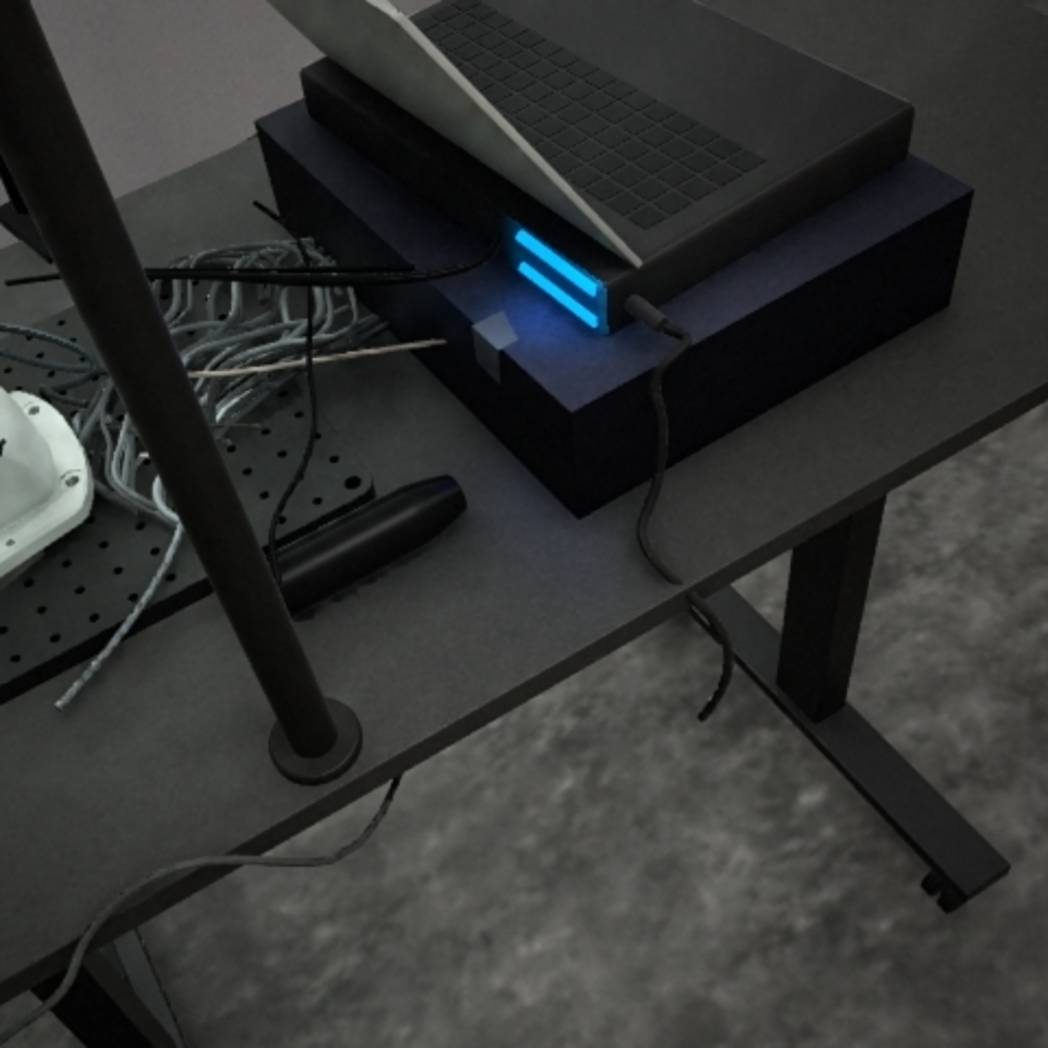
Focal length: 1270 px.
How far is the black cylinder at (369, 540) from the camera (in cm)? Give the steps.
Physical size ≈ 3.8 cm
Edge pixels: (353, 510), (384, 567)
Size in the image = √((384 - 353)² + (567 - 510)²) = 65 px
Depth = focal length · physical size / size in the image = 1270 · 3.8 / 65 = 74.2 cm
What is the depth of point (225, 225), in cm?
102.2
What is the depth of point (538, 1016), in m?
1.535
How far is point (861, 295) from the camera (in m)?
0.773
